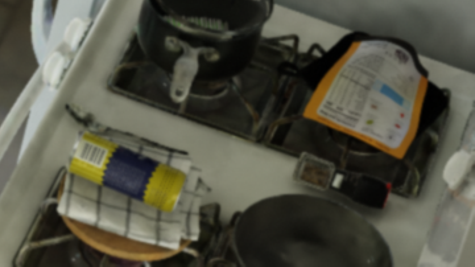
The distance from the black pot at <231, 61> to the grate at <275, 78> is 0.10 meters.
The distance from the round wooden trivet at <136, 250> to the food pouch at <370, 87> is 0.47 meters.
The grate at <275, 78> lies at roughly 4.28 meters from the camera.
